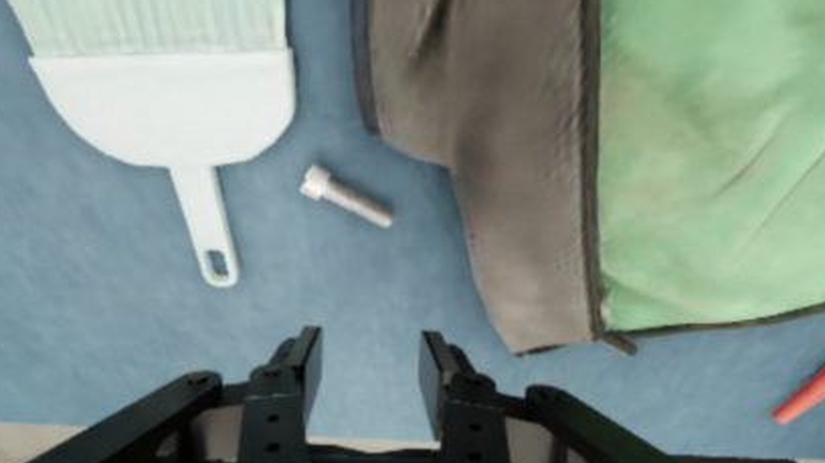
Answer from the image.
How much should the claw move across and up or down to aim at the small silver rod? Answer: You'd go 0.003 meters left and 0.054 meters up.
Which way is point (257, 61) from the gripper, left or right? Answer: Looks like left.
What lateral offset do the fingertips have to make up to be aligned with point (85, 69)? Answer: For point (85, 69): 0.127 meters left.
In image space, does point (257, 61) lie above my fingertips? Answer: Yes.
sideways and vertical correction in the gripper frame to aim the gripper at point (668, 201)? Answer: The gripper should go 0.139 meters right and 0.058 meters up.
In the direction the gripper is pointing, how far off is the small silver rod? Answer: Roughly 0.060 meters ahead of the tips.
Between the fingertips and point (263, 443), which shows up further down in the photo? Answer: Point (263, 443) is further down in the photo.
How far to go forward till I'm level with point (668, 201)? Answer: Point (668, 201) is 0.047 meters ahead.
